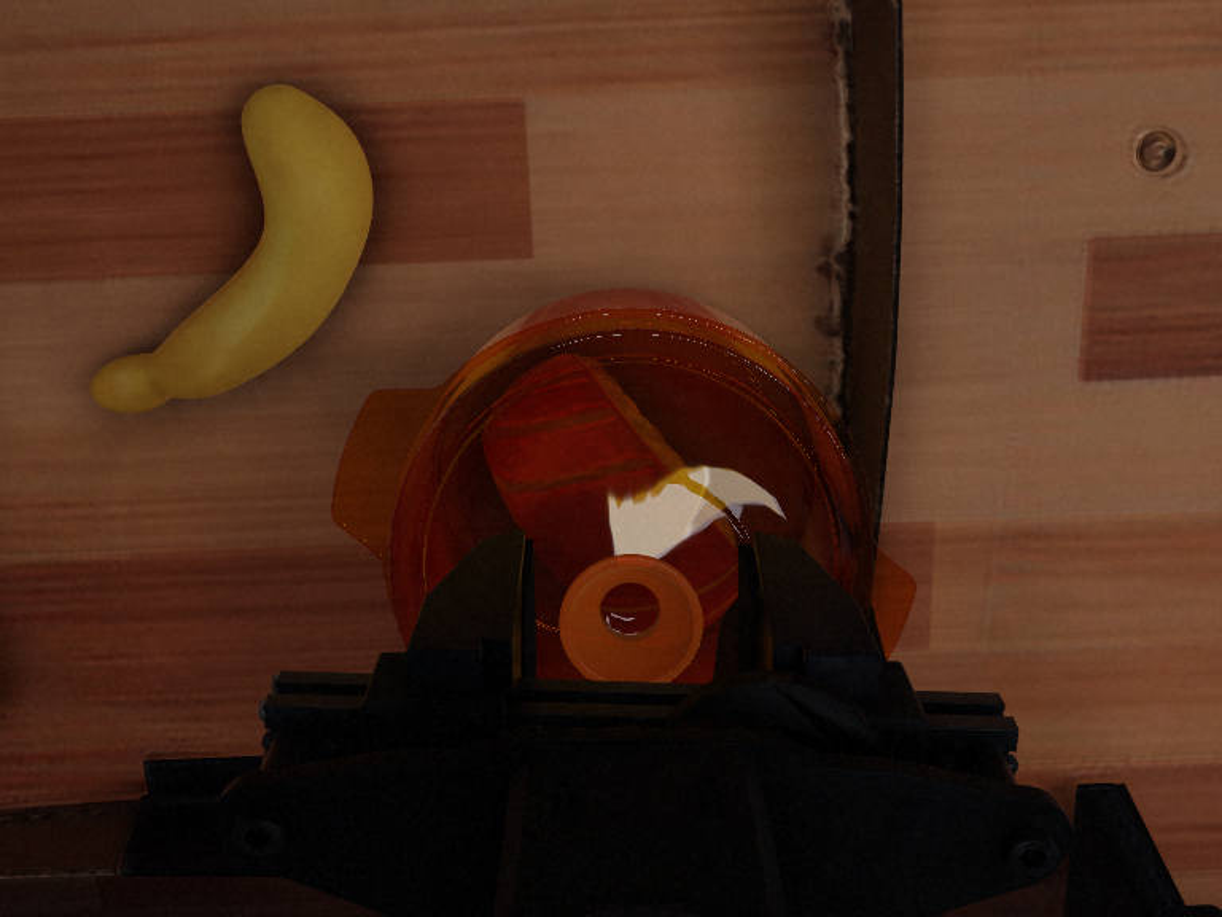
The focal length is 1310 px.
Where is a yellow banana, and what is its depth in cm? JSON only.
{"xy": [266, 306], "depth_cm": 23.8}
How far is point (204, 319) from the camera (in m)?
0.244
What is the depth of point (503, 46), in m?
0.241
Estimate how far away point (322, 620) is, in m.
0.278
